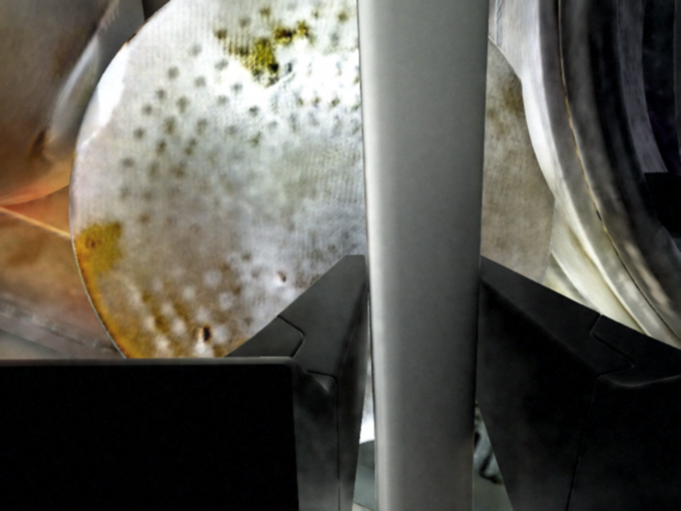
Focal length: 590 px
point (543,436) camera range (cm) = 7.4
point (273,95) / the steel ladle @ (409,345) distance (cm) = 25.9
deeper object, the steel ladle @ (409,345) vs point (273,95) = point (273,95)
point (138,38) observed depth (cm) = 28.3
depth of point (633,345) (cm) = 6.8
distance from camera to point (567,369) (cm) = 6.6
